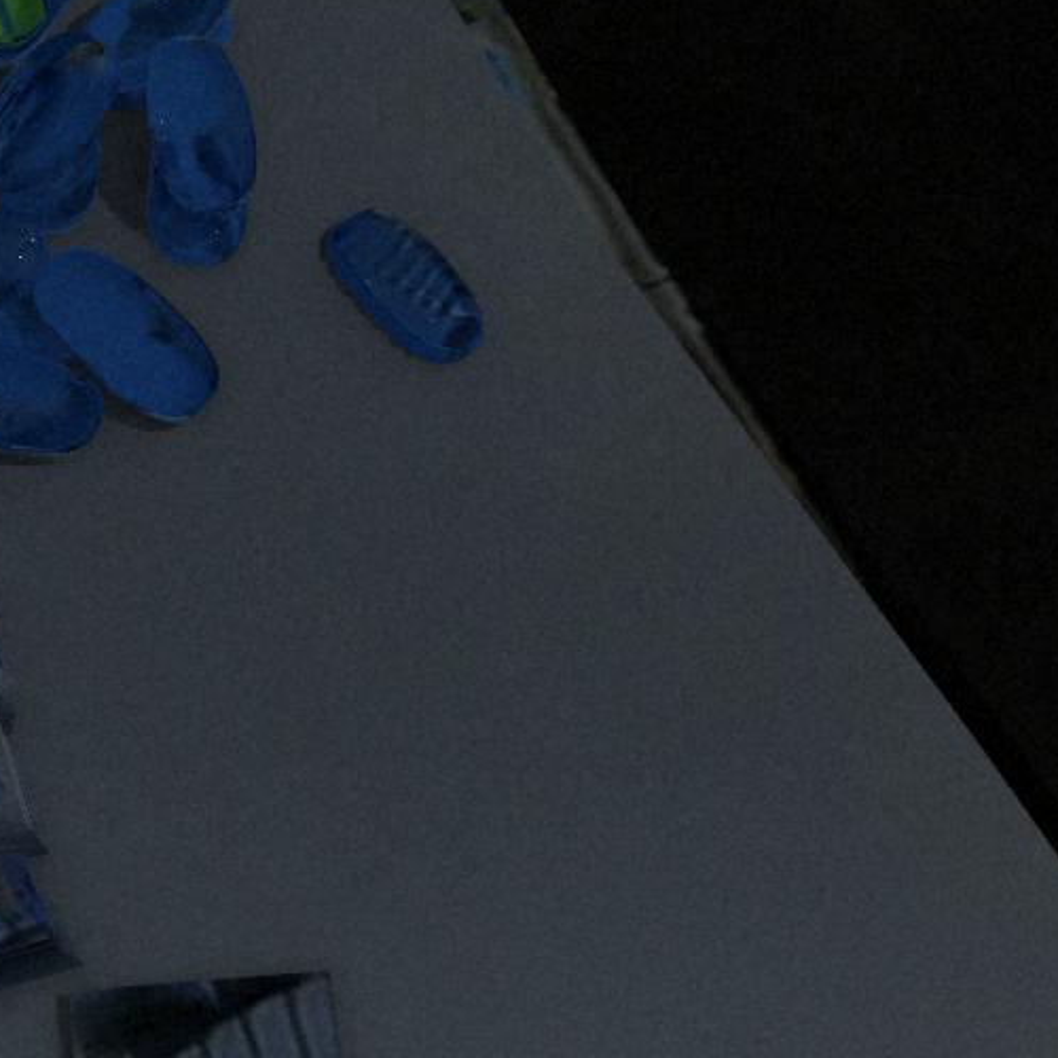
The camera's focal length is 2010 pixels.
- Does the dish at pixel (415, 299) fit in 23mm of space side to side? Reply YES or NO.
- NO
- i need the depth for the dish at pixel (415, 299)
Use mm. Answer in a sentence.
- I'd say 1141mm.
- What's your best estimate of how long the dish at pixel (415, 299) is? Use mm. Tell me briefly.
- 107mm or so.
